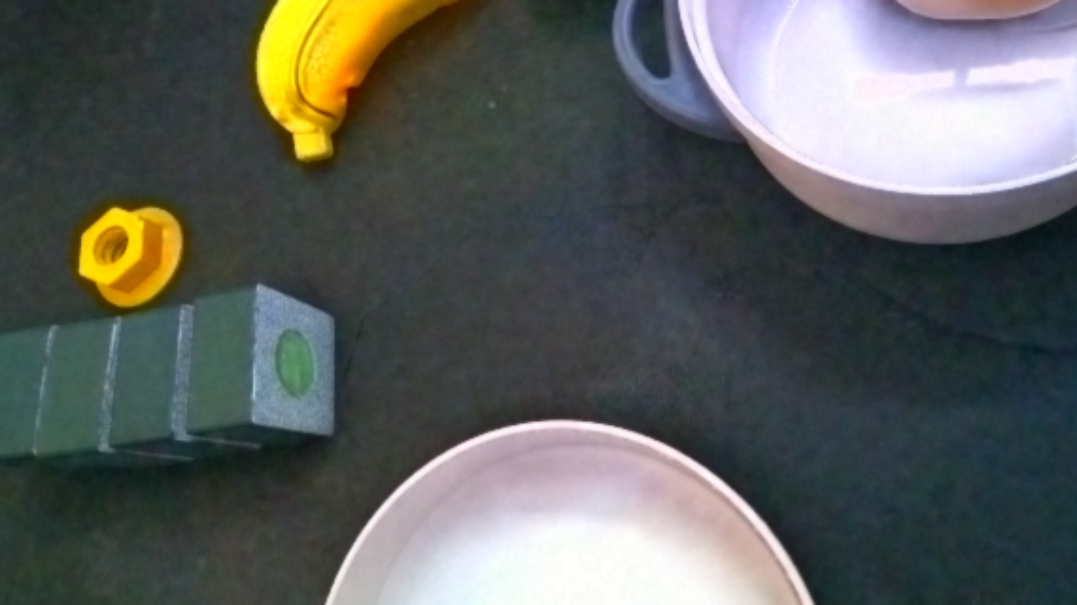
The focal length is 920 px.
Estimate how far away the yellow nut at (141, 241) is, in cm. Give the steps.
Actual size ≈ 3.4 cm
Endpoints: (96, 288), (170, 213)
Size in the image = sqrt((170 - 96)^2 + (288 - 213)^2) = 105 px
Depth = focal length * actual size / size in the image = 920 * 3.4 / 105 = 29.8 cm
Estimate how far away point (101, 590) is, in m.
0.269
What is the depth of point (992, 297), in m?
0.226
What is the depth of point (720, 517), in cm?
21.4
